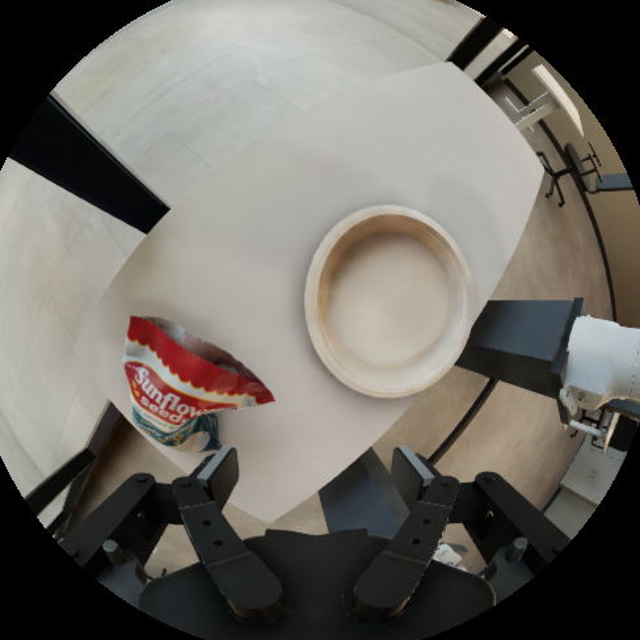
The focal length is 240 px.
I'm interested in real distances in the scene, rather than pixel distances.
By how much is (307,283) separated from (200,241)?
13.0cm

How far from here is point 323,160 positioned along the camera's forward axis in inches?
9.65

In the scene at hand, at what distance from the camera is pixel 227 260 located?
235 mm

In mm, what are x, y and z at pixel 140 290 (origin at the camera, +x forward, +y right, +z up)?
(219, -207, 33)

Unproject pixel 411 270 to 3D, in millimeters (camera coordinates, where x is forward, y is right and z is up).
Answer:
(270, 111, 59)

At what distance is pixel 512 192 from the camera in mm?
306

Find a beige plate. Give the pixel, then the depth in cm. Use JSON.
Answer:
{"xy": [413, 297], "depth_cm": 27.1}

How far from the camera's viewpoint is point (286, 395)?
0.255 metres

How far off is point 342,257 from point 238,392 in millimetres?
176

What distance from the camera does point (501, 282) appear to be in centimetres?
119.5

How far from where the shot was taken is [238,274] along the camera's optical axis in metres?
0.238

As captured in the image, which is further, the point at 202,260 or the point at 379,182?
the point at 379,182

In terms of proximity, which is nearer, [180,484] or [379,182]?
[180,484]

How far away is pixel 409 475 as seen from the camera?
87 millimetres

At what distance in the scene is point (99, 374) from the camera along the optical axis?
21.1cm

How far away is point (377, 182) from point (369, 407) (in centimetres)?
27.9

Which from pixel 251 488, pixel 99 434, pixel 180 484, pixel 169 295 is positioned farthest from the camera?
pixel 99 434

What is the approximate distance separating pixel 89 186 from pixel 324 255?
251 mm
